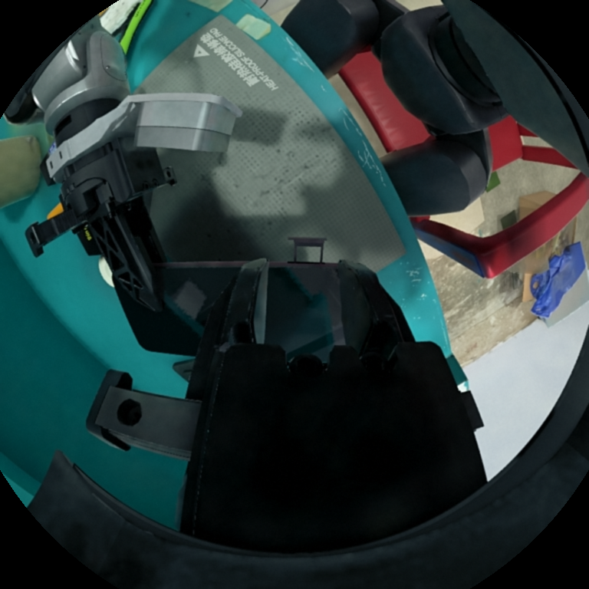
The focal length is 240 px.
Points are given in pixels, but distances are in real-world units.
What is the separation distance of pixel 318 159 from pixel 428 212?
0.552 ft

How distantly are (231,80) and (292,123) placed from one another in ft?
0.237

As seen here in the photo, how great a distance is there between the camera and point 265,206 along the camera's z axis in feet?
0.683

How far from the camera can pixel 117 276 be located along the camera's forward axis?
0.375 feet

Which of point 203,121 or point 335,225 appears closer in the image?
point 203,121

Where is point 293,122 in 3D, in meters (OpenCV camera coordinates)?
(-0.001, -0.149, 0.167)

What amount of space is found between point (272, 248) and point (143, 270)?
0.133m

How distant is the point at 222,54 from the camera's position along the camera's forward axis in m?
0.126

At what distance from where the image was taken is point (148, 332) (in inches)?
6.20

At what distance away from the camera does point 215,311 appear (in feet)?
0.233

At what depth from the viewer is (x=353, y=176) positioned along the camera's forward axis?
0.193 m

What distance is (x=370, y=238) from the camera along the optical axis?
0.225 m

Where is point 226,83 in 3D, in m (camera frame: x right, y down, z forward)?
(-0.060, -0.186, 0.144)

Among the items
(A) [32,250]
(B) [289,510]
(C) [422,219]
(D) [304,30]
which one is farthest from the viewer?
(C) [422,219]

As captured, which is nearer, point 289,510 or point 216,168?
point 289,510

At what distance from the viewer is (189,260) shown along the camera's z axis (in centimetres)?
23.5

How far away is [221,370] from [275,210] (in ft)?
0.659
